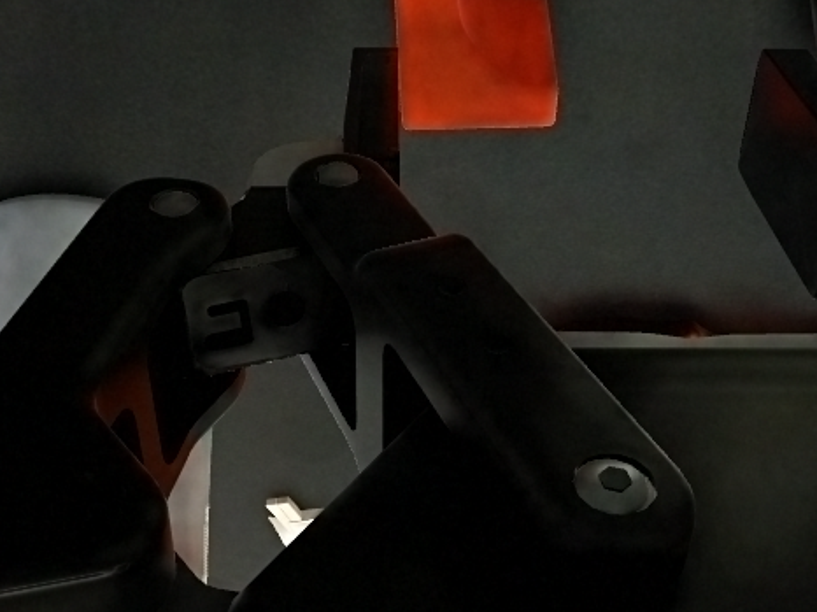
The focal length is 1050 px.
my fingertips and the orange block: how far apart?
25 millimetres
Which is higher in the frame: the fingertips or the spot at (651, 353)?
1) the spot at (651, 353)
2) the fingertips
2
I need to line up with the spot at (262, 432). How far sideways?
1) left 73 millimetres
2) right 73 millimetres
1
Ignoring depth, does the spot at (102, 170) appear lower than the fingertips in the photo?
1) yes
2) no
1
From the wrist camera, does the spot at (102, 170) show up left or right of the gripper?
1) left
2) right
1
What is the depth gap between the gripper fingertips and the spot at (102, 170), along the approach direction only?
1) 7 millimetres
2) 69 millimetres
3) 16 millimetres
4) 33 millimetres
2
